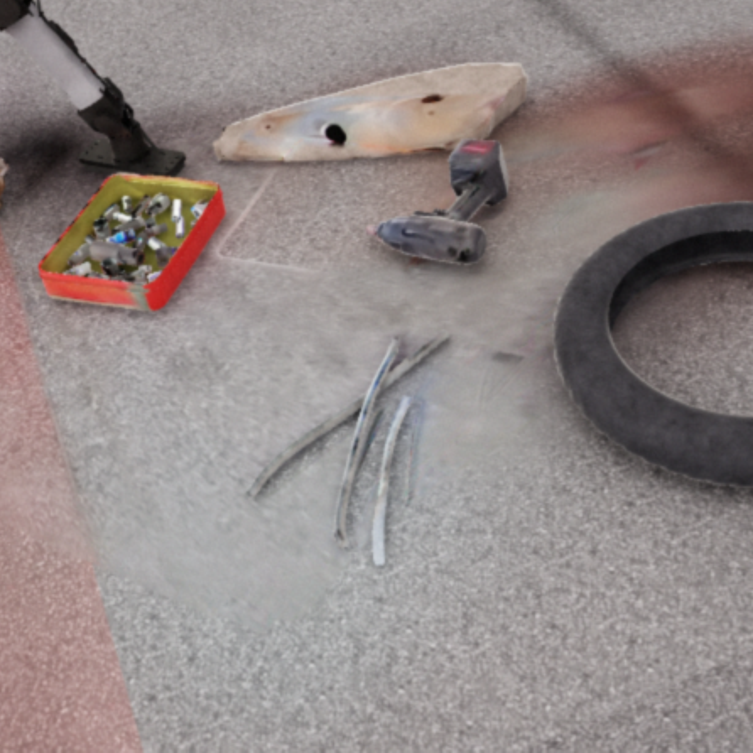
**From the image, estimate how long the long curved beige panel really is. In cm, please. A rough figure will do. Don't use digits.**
fifty-seven centimetres

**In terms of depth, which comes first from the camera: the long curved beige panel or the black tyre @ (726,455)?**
the black tyre

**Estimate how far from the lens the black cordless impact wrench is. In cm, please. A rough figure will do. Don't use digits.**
two hundred nineteen centimetres

